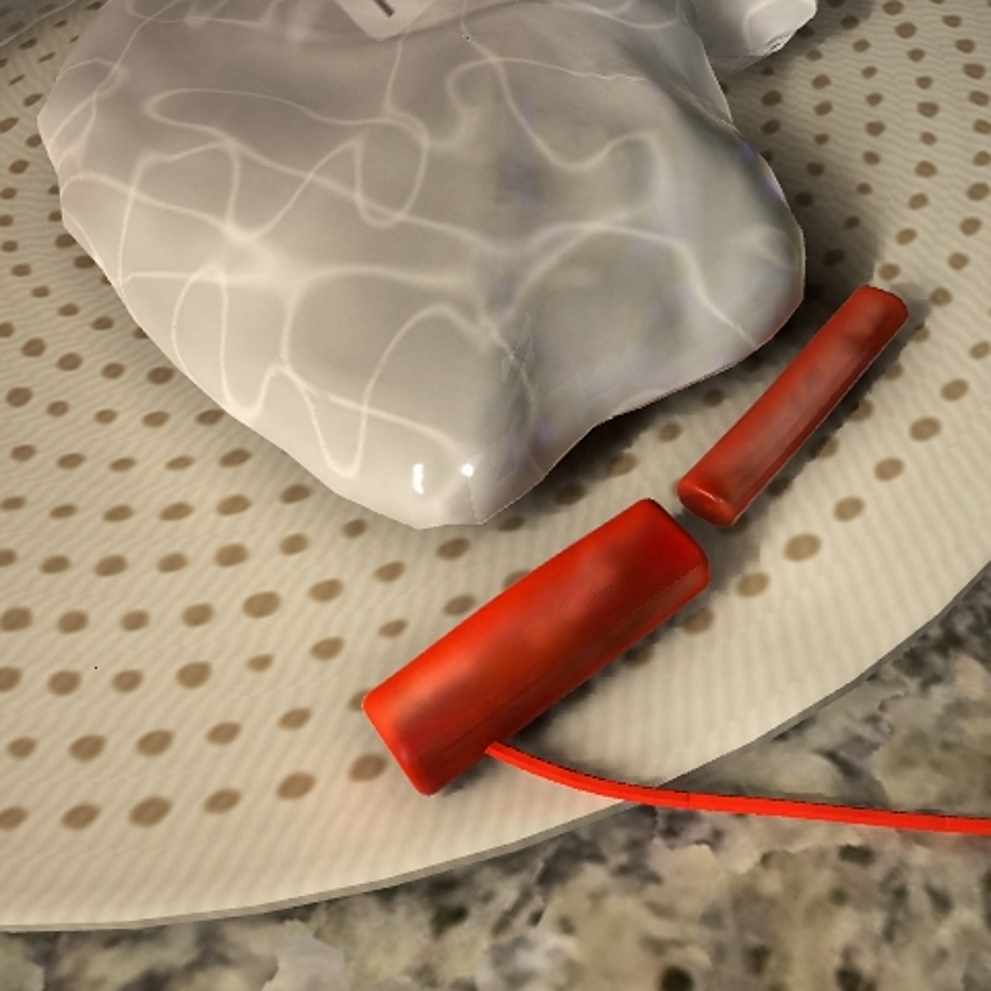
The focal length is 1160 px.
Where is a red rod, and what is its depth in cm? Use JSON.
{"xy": [826, 368], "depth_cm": 22.9}
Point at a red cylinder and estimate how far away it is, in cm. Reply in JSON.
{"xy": [663, 558], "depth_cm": 20.0}
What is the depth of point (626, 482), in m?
0.228
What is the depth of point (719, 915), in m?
0.179
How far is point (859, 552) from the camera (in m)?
0.212
